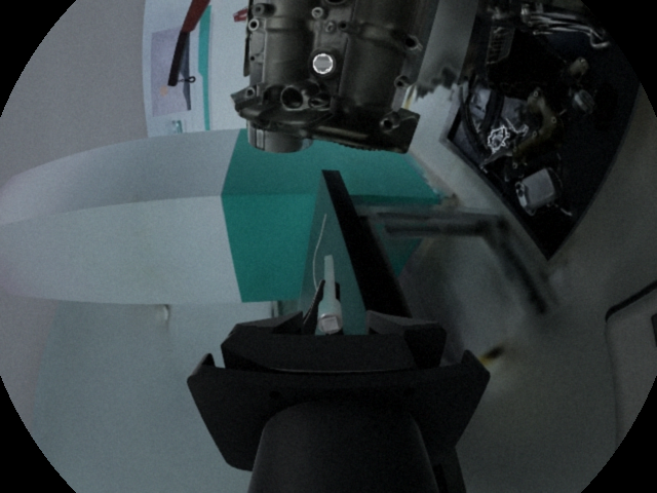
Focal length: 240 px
measured depth of the brown cast housing at pixel column 536, row 147: 47.4 centimeters
the black boxy engine component at pixel column 523, row 74 z distance from camera: 41.8 centimeters
viewer distance to the silver rounded box at pixel column 543, row 199: 46.2 centimeters
the black curved strips at pixel column 467, row 103 observed depth: 71.5 centimeters
